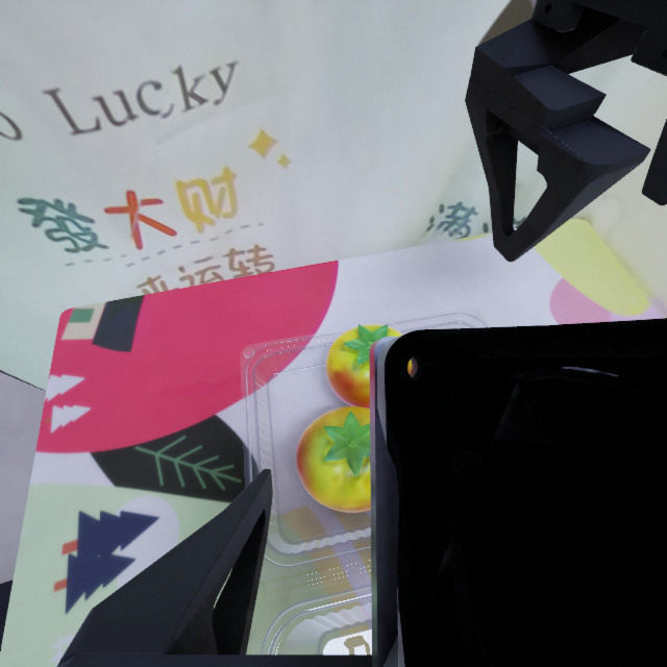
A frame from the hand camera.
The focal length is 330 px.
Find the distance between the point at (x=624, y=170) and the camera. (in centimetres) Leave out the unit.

10.2

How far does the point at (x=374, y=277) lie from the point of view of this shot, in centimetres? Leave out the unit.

36.1

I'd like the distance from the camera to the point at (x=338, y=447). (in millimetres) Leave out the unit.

209

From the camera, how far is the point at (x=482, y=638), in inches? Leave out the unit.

0.6

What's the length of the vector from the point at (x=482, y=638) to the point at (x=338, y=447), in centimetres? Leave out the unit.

20.2

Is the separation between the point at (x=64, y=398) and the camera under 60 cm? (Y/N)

Y

